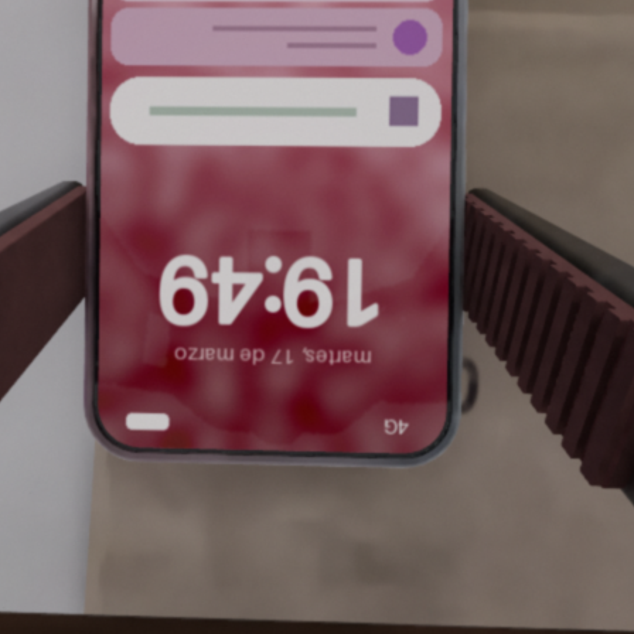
For this photo, is the spot at pixel (111, 443) or the spot at pixel (116, 520) closer to the camera? Return JSON.
Answer: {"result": "spot at pixel (111, 443)"}
What's the z-distance of the spot at pixel (188, 364) from the camera (mm)? Return JSON.
Answer: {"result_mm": 93}
What's the depth to the spot at pixel (586, 268) (mm)? Return JSON.
Answer: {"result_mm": 65}
Camera-to-spot at pixel (423, 496) range (mm)? Return JSON.
Answer: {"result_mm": 163}
Please tell me the depth of the spot at pixel (319, 140) as seen from the camera. (Unit: mm) Return JSON.
Answer: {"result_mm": 90}
need distance the spot at pixel (116, 520) to the spot at pixel (586, 268)
(Unit: mm) Return JSON.
Answer: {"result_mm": 157}
Any idea how far the spot at pixel (188, 364) is from the spot at pixel (319, 140) (mm)? Return JSON.
Answer: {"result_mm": 50}
Distance, the spot at pixel (423, 496) to the spot at pixel (111, 443) (mm)? Return JSON.
Answer: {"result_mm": 106}
